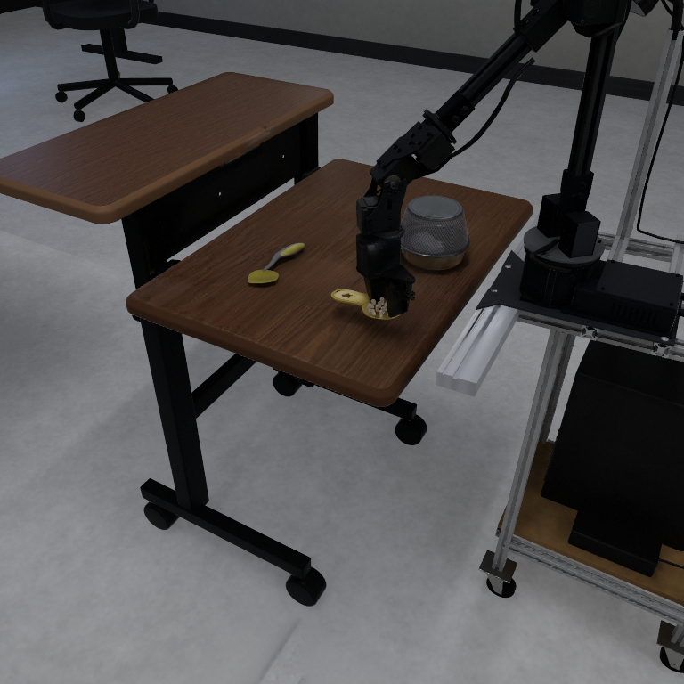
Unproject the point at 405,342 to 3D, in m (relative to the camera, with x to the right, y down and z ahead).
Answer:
(0.082, 0.001, 0.850)

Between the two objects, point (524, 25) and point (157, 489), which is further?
point (157, 489)

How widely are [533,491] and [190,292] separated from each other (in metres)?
0.741

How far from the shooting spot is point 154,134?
1068mm

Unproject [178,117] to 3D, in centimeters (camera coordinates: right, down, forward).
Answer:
(-28.0, -38.5, 113.5)

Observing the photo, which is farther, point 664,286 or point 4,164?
point 4,164

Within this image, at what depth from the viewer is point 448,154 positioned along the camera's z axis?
698 mm

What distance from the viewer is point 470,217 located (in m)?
1.137

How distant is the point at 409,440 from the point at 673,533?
602 millimetres

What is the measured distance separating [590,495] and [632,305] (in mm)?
492

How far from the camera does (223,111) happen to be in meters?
1.161

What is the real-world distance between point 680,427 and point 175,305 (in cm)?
77.6

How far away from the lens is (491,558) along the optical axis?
1238 mm

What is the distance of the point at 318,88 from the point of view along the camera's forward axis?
1.278m

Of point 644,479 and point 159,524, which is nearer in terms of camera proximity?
point 644,479

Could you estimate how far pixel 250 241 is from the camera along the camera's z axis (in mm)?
1059

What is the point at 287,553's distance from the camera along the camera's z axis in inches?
47.59
